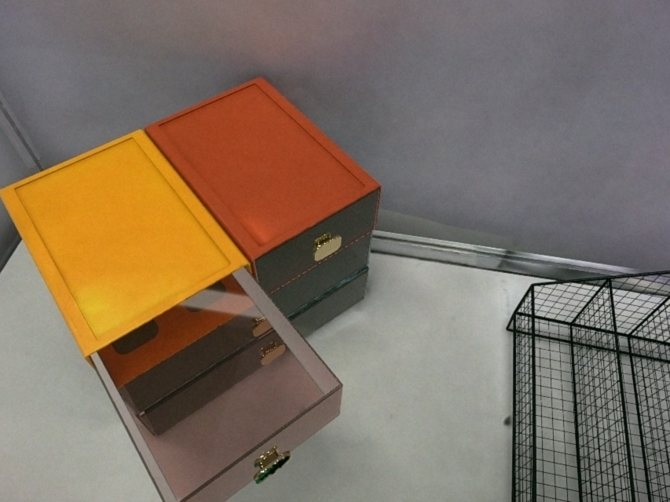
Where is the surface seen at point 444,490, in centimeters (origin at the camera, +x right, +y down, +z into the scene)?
(12.6, 27.5, 59.6)

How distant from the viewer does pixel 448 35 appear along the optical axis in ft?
1.929

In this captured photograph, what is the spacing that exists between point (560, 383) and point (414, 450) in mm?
214

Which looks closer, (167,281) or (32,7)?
(167,281)

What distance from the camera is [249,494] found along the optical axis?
0.590 metres

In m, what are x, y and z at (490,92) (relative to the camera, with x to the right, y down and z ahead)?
(0.191, -0.195, 0.638)

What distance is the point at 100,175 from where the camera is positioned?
1.830 ft

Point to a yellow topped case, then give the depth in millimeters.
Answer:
(162, 356), 513 millimeters

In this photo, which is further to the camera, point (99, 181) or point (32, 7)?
point (32, 7)

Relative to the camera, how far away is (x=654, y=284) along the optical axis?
78.1cm

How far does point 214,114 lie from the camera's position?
2.029 feet

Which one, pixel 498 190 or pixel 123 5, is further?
pixel 498 190

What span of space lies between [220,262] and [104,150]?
0.212m

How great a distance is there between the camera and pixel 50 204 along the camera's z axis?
0.533m

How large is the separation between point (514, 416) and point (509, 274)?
238 millimetres

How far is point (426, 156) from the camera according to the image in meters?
0.739

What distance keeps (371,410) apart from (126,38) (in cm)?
56.8

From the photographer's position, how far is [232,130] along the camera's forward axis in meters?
0.603
